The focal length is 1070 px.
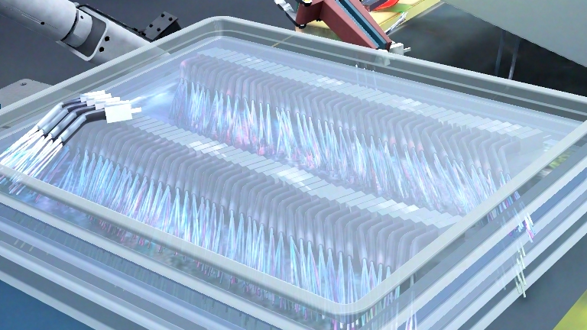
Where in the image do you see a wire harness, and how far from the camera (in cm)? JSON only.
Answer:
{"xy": [45, 131], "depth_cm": 73.8}

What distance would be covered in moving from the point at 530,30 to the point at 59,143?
34.2 cm

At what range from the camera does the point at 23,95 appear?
1.857 metres

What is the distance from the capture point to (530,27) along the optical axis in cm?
76.8

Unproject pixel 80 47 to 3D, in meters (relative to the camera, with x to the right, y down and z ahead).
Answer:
(-0.201, -0.111, 1.009)

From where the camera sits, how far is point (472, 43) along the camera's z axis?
3.207 feet

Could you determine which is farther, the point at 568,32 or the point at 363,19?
the point at 363,19

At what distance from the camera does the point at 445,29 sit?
1.014m

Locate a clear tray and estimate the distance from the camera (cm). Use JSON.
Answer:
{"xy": [209, 308], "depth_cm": 56.5}

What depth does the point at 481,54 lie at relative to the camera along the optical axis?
952 millimetres

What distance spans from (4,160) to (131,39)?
1.094ft

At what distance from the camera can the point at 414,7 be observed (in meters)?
1.048

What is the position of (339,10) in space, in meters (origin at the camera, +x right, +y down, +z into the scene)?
(0.038, -0.128, 0.887)

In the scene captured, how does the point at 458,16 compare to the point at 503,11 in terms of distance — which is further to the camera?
the point at 458,16

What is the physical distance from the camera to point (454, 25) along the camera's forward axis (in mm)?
1021

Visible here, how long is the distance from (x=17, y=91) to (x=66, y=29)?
93.1 centimetres

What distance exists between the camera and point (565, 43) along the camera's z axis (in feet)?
2.482

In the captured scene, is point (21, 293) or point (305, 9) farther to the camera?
point (305, 9)

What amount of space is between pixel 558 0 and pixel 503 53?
0.205 meters
